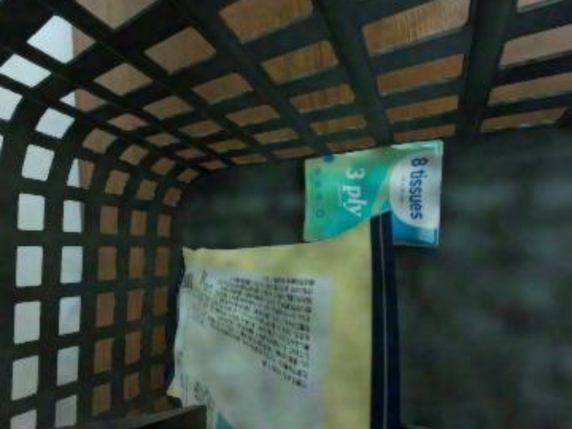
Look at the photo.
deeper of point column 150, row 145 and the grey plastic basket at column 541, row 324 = point column 150, row 145
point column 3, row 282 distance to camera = 5.7 inches
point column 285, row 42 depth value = 3.7 inches
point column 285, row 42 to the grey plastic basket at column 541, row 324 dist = 6.6 inches
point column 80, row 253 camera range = 15.7 inches
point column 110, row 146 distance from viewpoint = 6.9 inches
